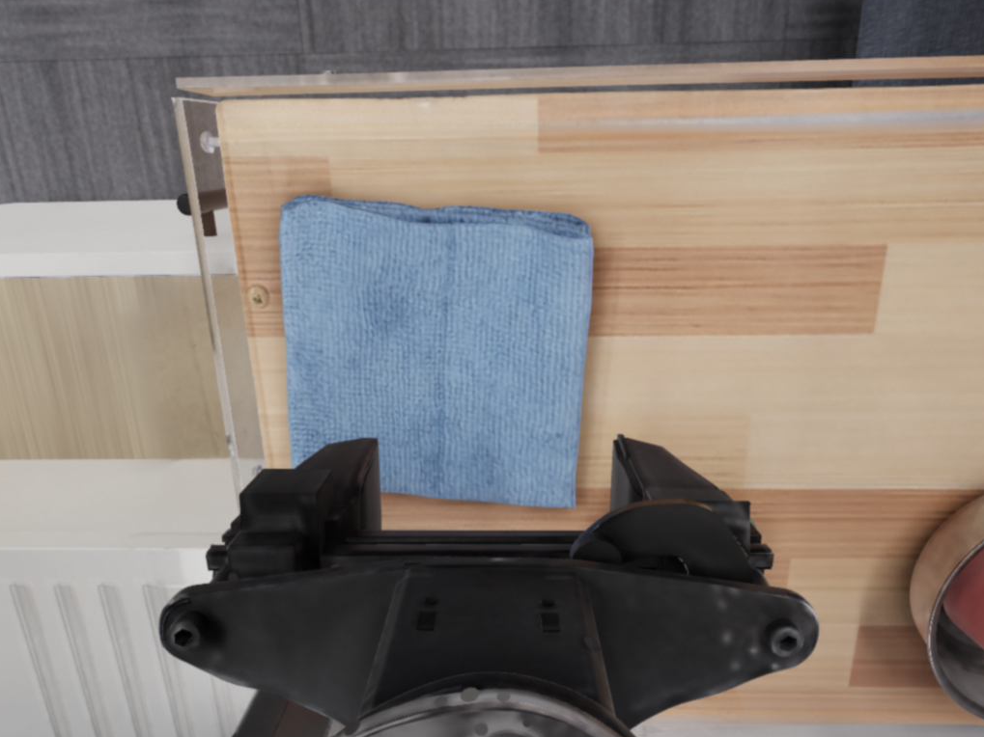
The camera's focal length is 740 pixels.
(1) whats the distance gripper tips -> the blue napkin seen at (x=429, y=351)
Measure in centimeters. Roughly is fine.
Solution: The gap is 9cm.
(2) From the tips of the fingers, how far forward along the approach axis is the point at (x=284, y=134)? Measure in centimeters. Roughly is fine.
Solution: About 9cm.
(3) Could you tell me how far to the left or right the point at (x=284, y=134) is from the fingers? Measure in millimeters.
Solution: About 70mm to the left, I think.
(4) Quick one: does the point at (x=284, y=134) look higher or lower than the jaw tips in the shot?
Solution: In the shot, the point at (x=284, y=134) appears higher than the jaw tips.
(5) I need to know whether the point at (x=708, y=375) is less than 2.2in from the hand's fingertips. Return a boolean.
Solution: false
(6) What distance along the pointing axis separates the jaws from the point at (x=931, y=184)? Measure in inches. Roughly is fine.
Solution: 3in more.
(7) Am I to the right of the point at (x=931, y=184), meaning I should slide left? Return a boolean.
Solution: false
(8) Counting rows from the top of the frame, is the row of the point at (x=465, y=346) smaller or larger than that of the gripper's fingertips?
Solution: The row number is smaller for the point at (x=465, y=346).
